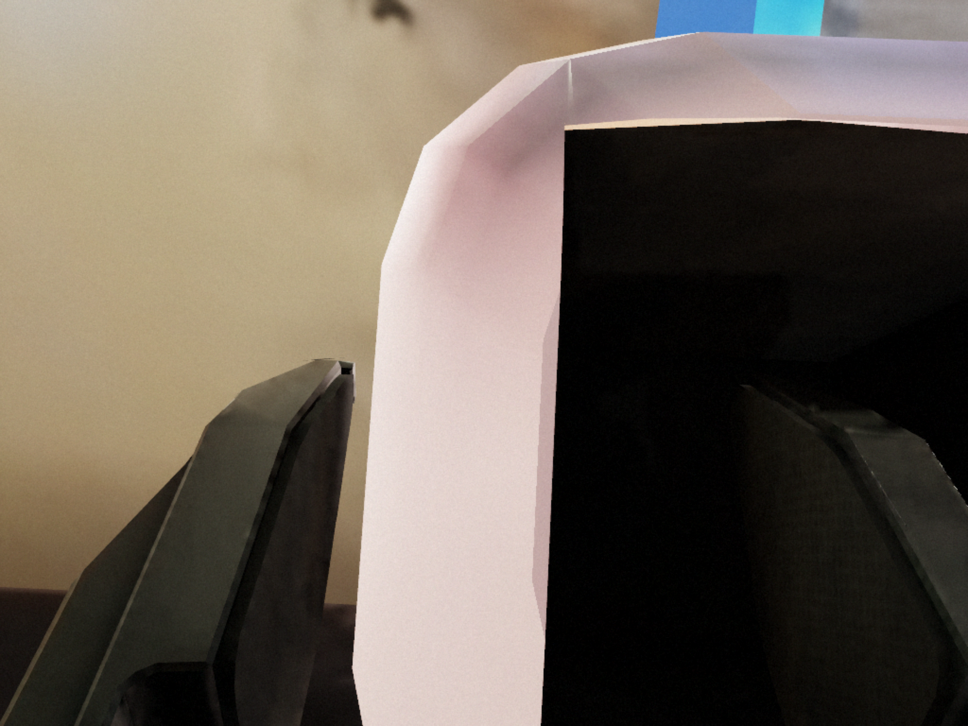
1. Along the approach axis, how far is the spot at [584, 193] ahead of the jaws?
For the fingertips to be even with the spot at [584, 193], the arm must advance 1.3 centimetres.
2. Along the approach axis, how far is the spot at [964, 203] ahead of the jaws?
For the fingertips to be even with the spot at [964, 203], the arm must advance 1.0 centimetres.
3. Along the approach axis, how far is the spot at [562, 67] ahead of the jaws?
For the fingertips to be even with the spot at [562, 67], the arm must advance 0.6 centimetres.
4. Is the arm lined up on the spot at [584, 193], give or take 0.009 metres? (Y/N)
N
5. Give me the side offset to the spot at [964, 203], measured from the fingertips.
The lateral offset of the spot at [964, 203] from the gripper fingertips is 4.9 centimetres right.
